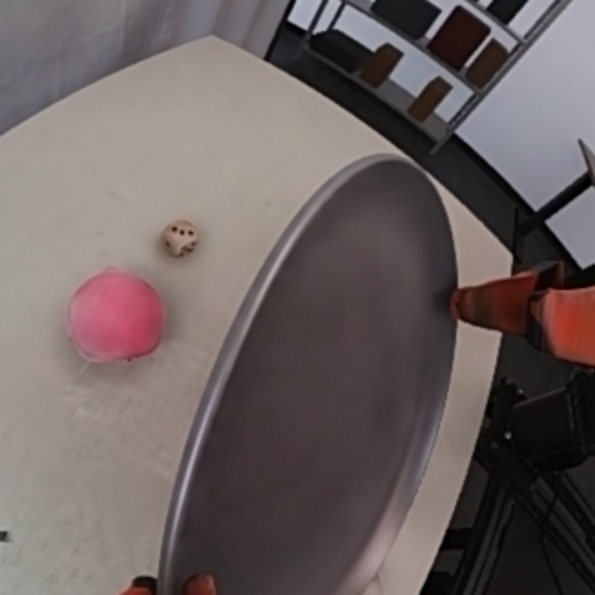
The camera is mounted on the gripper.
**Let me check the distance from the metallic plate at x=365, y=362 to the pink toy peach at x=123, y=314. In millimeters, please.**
179 mm

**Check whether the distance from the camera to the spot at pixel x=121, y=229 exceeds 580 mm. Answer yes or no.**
no

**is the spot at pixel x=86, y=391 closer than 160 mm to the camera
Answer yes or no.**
no

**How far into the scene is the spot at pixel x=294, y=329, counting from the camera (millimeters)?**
132 mm

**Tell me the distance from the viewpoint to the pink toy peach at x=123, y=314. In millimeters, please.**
280 mm

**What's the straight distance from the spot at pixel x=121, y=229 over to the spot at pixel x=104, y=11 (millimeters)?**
412 mm

